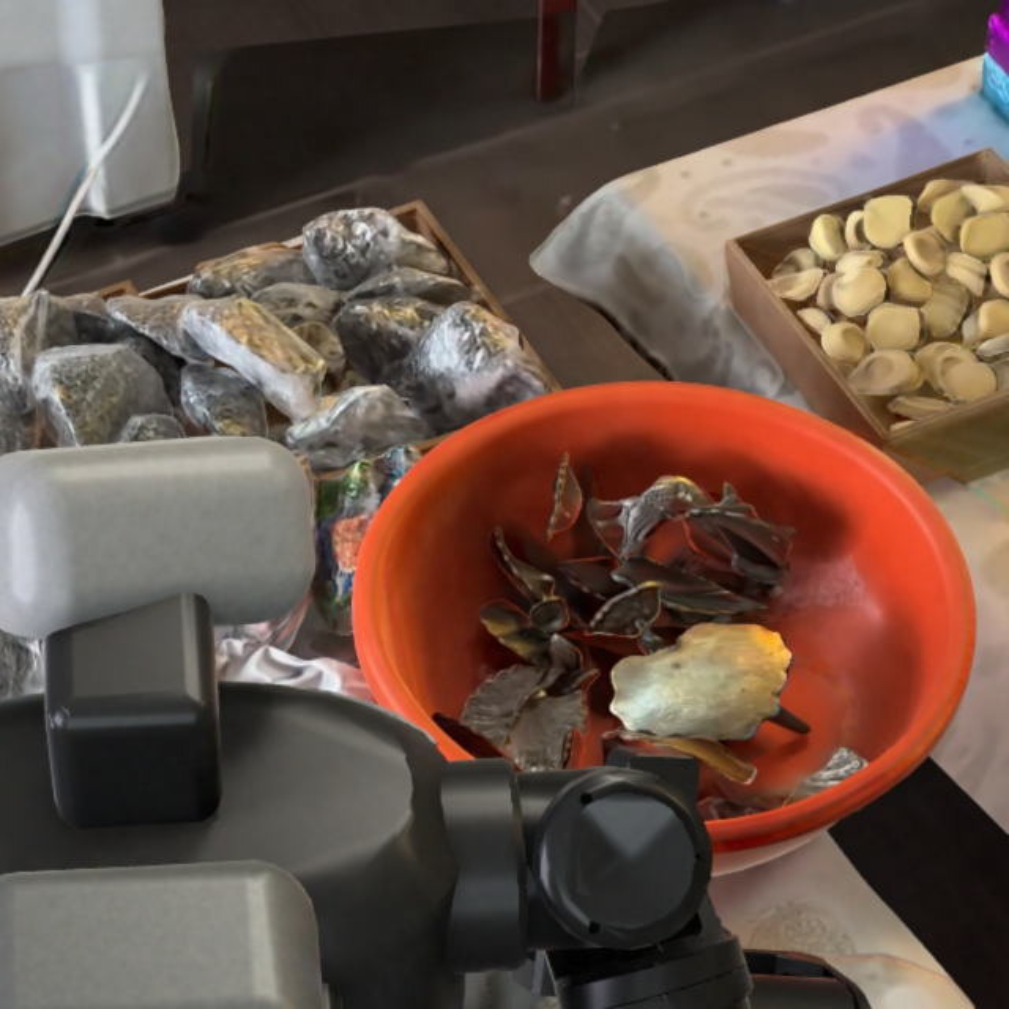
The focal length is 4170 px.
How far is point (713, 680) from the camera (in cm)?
274.3
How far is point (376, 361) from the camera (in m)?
2.991
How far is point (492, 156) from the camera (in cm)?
426.4
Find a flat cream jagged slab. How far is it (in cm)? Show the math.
Location: (707, 697)
Endpoints: (611, 677), (786, 685)
Size in pixels = √((786 − 611)² + (685 − 677)²) = 175 px
Physical size ≈ 11.7 cm
Depth = focal length × physical size / size in pixels = 4170 × 11.7 / 175 = 278.8 cm
